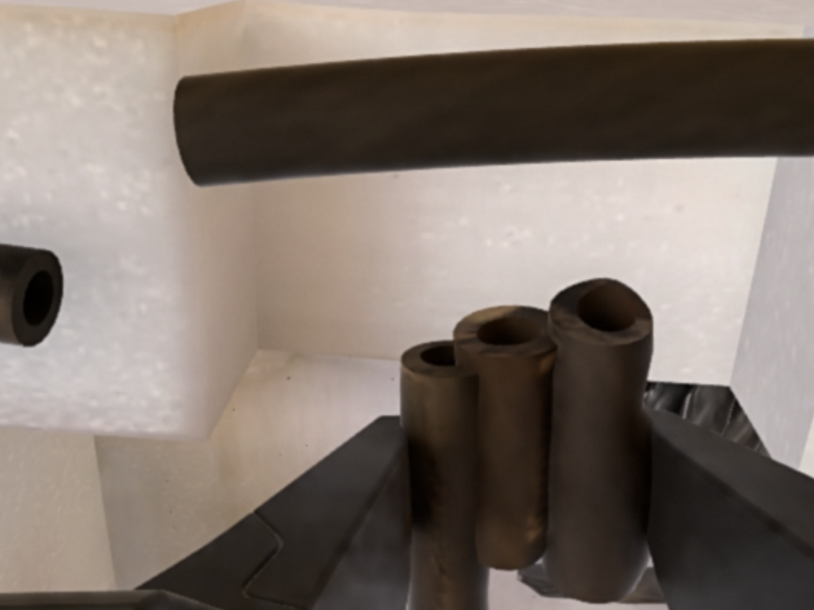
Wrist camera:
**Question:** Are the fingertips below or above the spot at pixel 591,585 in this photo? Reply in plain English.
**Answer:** In the photo, the fingertips are above the spot at pixel 591,585.

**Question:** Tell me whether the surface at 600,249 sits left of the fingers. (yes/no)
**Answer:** no

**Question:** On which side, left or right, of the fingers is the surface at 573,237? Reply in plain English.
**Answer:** The surface at 573,237 is positioned to the gripper's right.

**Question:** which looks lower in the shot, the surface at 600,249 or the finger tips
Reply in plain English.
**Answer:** The finger tips are lower in the shot.

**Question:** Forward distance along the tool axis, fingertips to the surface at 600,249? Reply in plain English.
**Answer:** The approach depth from the fingertips to the surface at 600,249 is about 2.1 cm.

